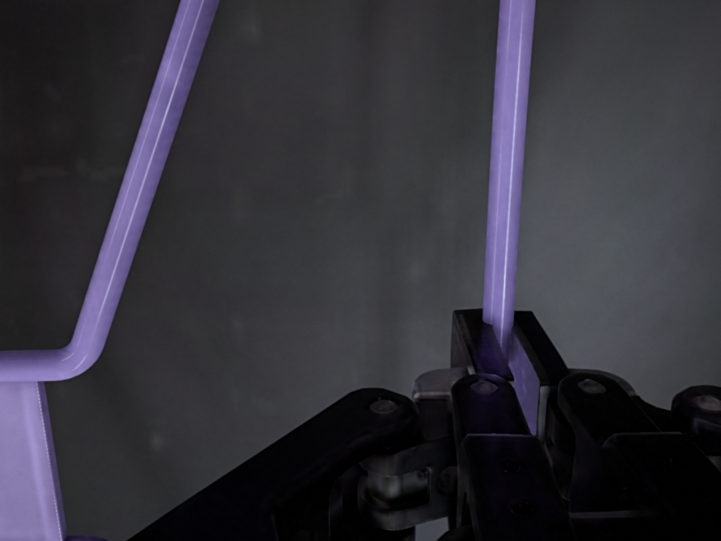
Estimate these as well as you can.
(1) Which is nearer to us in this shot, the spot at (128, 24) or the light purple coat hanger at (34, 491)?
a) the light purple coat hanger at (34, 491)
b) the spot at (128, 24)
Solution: a)
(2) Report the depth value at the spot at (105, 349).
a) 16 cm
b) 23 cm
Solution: b)
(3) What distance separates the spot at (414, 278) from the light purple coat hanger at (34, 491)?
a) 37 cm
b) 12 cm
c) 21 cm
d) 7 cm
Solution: b)
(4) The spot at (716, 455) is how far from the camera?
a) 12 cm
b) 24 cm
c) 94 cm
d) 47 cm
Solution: a)
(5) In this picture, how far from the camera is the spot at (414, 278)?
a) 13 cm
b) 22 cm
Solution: b)
